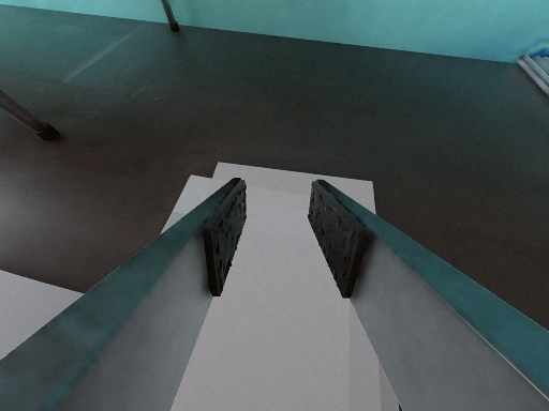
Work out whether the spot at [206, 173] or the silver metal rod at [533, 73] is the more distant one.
The silver metal rod at [533, 73]
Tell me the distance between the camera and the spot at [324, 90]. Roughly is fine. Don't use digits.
Twenty-three centimetres
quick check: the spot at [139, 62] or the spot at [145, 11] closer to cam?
The spot at [139, 62]
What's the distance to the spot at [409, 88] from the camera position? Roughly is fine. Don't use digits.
Twenty-three centimetres
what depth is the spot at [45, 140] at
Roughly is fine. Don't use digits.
Seventeen centimetres
